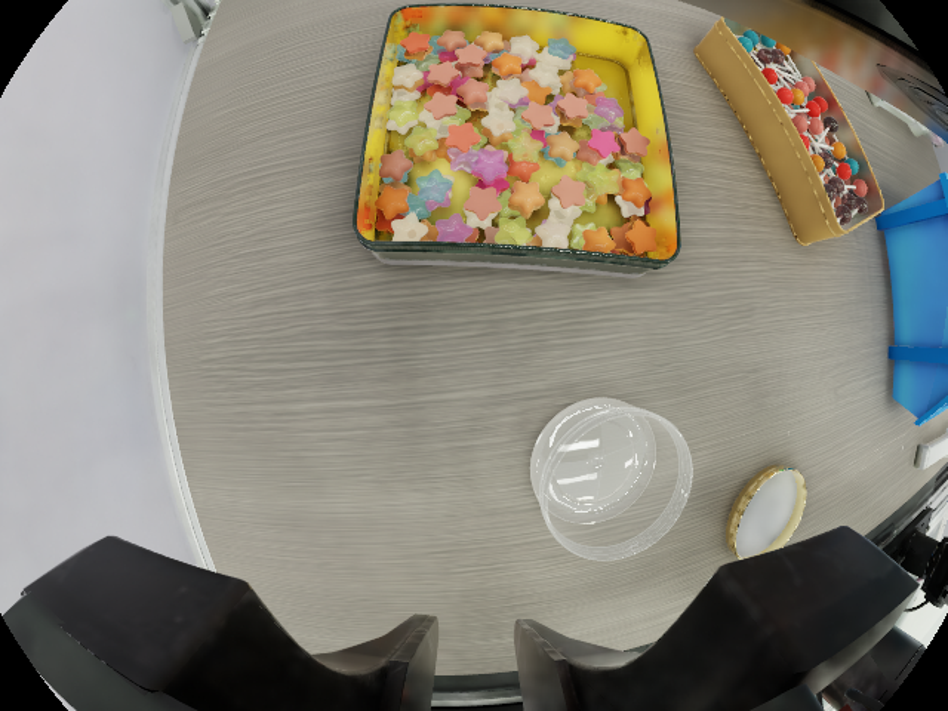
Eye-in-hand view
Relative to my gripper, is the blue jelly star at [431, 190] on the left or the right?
Left.
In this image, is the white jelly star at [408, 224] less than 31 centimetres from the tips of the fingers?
Yes.
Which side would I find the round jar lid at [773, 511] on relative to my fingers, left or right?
Right.
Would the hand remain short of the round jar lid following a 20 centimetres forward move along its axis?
No.
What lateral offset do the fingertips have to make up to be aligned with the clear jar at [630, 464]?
Right: 9.8 centimetres.
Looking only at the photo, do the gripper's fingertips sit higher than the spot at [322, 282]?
No.
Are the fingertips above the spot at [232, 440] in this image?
No.
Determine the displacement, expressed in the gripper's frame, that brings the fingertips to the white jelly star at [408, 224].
Left: 3.6 centimetres, up: 13.7 centimetres, forward: 11.4 centimetres.
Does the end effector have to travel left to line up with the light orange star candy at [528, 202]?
No.
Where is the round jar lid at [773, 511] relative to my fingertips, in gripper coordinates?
Right: 24.8 centimetres, down: 6.4 centimetres, forward: 10.4 centimetres.
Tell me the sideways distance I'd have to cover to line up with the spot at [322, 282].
Left: 9.2 centimetres.
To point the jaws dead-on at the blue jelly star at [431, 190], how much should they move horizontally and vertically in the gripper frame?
Left: 2.3 centimetres, up: 15.6 centimetres.
